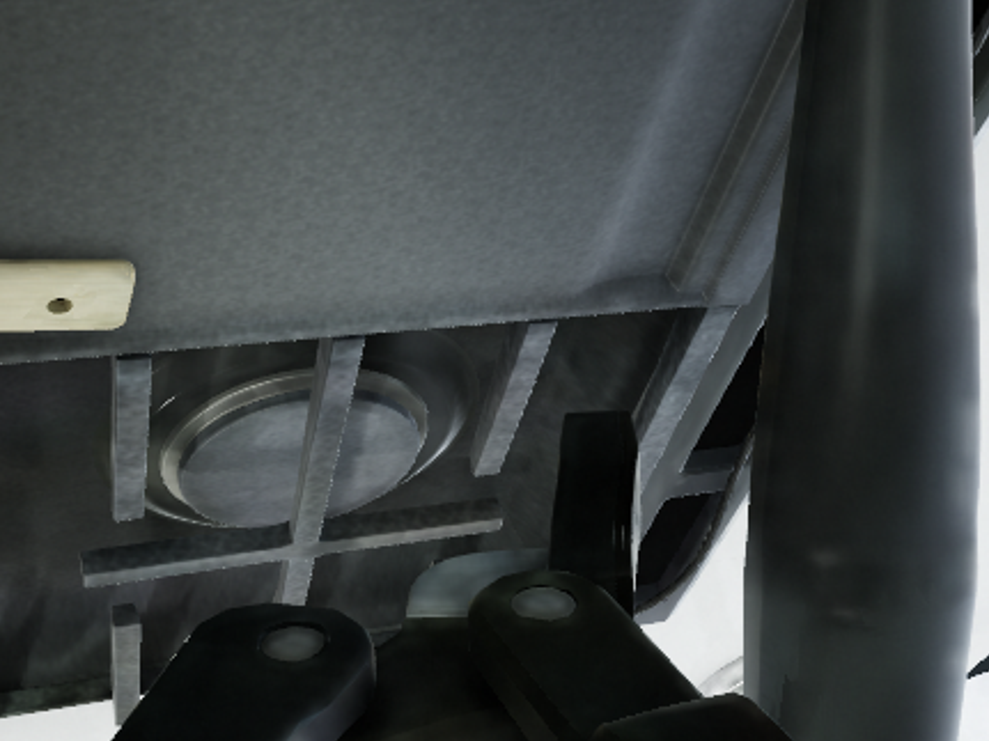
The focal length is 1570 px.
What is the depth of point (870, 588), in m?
0.196
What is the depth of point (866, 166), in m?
0.180
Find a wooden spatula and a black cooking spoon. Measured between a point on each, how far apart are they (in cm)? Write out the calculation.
Wooden spatula: pixel (88, 301), depth ≈ 40.7 cm
Black cooking spoon: pixel (891, 418), depth ≈ 18.9 cm
Offset across the image ≈ 17.5 cm
Depth offset = 40.7 - 18.9 = 21.8 cm
Straight-line distance = √(offset across the image² + depth offset²) = √(17.5² + 21.8²) = 28.0 cm
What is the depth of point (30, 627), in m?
0.630
